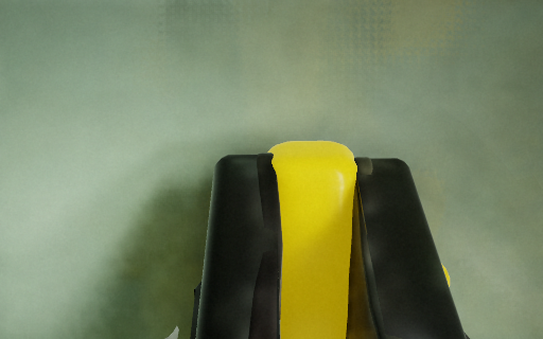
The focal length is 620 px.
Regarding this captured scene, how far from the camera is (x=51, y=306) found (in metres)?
0.089

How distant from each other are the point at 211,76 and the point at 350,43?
0.018 m

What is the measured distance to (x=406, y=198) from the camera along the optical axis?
64mm

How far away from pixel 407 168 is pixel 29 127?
0.146ft

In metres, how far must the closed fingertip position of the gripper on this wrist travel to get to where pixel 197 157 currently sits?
0.019

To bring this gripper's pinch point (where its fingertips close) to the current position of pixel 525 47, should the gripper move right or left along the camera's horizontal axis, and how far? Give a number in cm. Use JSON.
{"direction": "right", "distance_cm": 2.5}

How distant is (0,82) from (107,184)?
22 mm

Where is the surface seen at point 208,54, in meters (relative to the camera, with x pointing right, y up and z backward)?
(-0.008, 0.014, -0.075)

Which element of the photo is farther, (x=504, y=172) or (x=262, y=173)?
(x=504, y=172)

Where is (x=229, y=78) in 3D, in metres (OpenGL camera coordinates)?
(-0.005, 0.012, -0.079)

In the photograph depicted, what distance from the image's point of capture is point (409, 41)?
7.5 cm

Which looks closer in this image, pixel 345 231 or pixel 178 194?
pixel 345 231

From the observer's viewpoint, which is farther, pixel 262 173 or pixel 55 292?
pixel 55 292

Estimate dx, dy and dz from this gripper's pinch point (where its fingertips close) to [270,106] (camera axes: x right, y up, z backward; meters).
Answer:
(-0.004, 0.014, -0.007)

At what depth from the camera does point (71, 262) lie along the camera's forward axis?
88 millimetres

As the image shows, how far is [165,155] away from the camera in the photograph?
0.086 m

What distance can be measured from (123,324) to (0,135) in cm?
3.5

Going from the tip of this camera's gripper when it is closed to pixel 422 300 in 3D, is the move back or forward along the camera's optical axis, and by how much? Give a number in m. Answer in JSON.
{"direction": "back", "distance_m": 0.025}

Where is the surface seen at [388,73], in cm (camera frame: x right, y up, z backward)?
(1.5, 1.2, -8.0)

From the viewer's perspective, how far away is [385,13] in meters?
0.071

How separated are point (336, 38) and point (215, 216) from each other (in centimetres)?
2.8

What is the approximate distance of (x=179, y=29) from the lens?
0.071m

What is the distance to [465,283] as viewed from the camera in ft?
0.325

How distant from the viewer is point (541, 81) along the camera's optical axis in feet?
0.246
